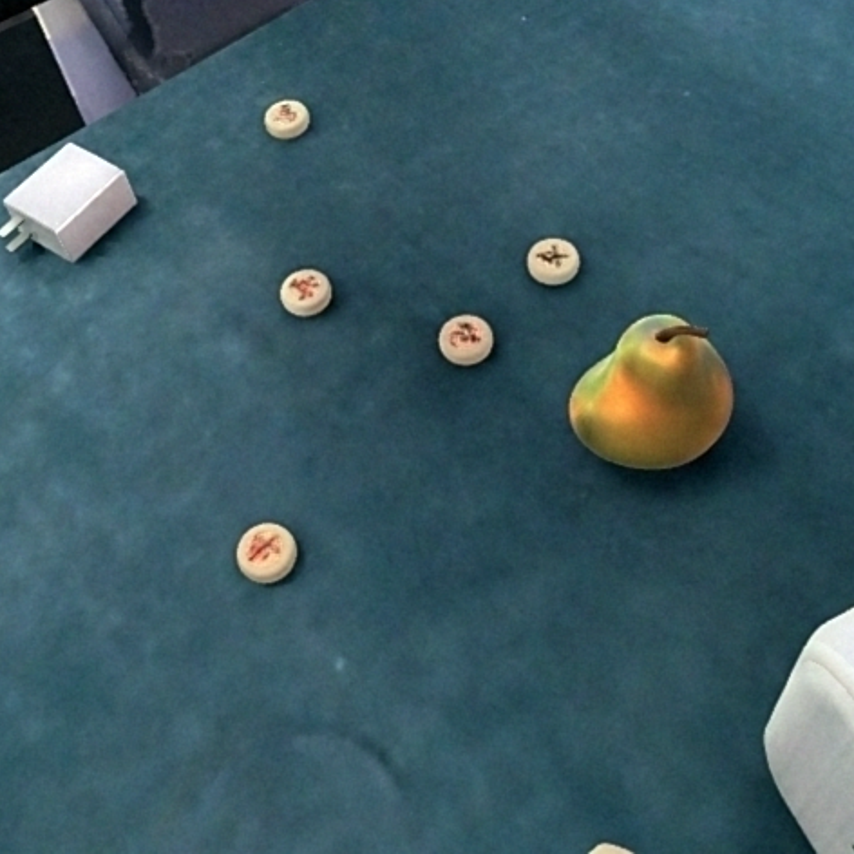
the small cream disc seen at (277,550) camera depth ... 50.6 cm
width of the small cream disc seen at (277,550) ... 2.7 cm
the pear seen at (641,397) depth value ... 46.6 cm
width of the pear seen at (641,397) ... 6.7 cm
